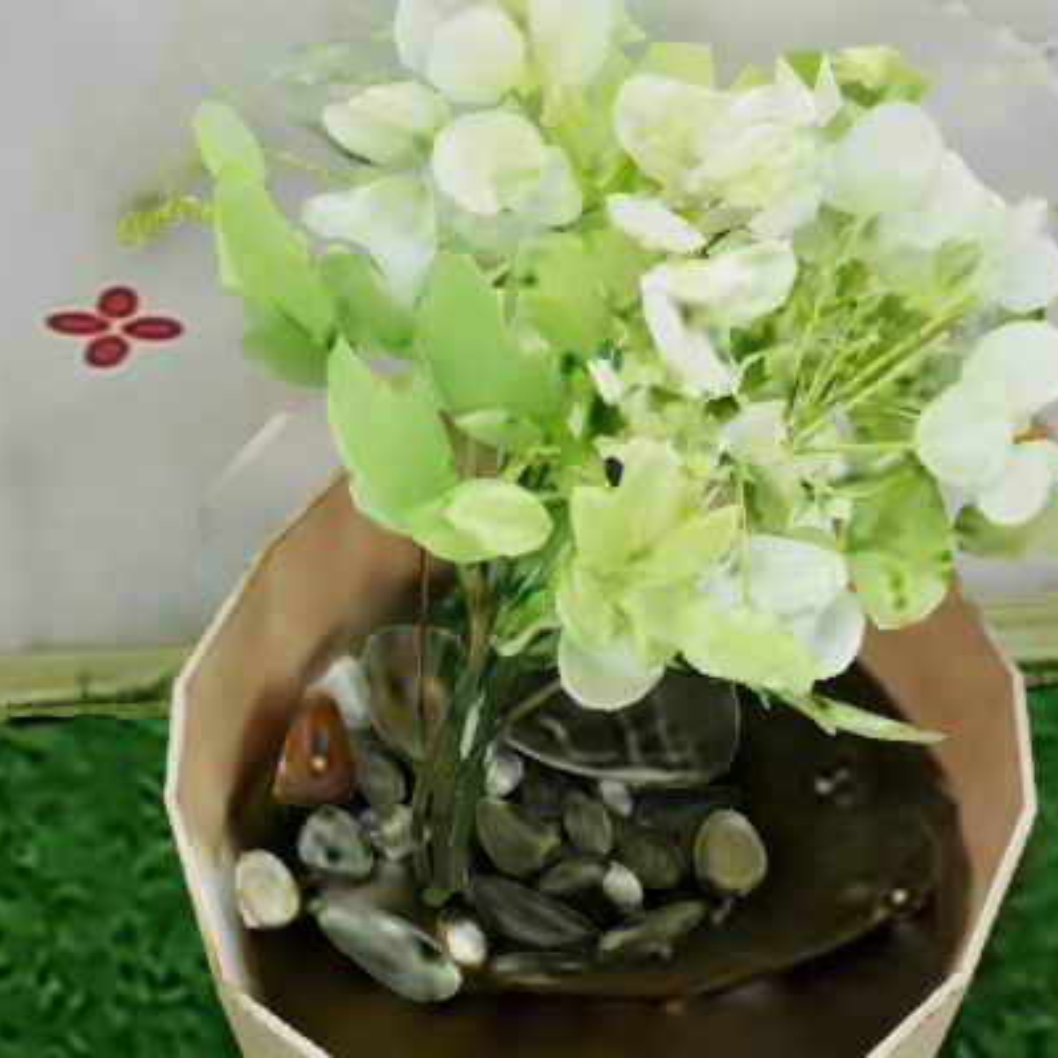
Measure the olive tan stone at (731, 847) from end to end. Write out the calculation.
Actual span ≈ 2.2 cm
Endpoints: (731, 809), (731, 896)
Span in pixels = 896 - 809 = 87 px
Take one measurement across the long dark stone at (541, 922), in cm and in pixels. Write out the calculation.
Actual span ≈ 3.2 cm
Endpoints: (471, 888), (588, 946)
Span in pixels = √((588 - 471)² + (946 - 888)²) = 131 px
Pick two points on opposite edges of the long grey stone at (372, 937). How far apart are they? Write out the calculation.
Actual span ≈ 3.9 cm
Endpoints: (323, 904), (454, 991)
Span in pixels = √((454 - 323)² + (991 - 904)²) = 157 px
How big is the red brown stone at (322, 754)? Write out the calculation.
Actual span ≈ 2.7 cm
Endpoints: (309, 806), (336, 701)
Span in pixels = √((336 - 309)² + (806 - 701)²) = 108 px
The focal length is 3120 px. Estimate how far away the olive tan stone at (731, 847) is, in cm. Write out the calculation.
Distance = focal length × actual span / span in pixels = 3120 × 2.2 / 87 = 78.9 cm
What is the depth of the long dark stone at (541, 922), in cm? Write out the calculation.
Distance = focal length × actual span / span in pixels = 3120 × 3.2 / 131 = 76.2 cm
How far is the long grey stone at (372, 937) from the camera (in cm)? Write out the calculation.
Distance = focal length × actual span / span in pixels = 3120 × 3.9 / 157 = 77.5 cm
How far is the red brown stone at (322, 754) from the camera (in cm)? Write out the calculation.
Distance = focal length × actual span / span in pixels = 3120 × 2.7 / 108 = 78.0 cm
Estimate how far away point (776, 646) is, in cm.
58.5
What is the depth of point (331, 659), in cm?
80.6
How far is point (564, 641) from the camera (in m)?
0.652
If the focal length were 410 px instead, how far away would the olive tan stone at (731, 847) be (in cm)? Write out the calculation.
Distance = focal length × actual span / span in pixels = 410 × 2.2 / 87 = 10.4 cm
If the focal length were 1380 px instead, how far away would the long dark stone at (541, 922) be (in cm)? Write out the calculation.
Distance = focal length × actual span / span in pixels = 1380 × 3.2 / 131 = 33.7 cm
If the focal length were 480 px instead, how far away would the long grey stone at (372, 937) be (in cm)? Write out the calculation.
Distance = focal length × actual span / span in pixels = 480 × 3.9 / 157 = 11.9 cm
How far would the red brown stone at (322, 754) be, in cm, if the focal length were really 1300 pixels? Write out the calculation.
Distance = focal length × actual span / span in pixels = 1300 × 2.7 / 108 = 32.5 cm
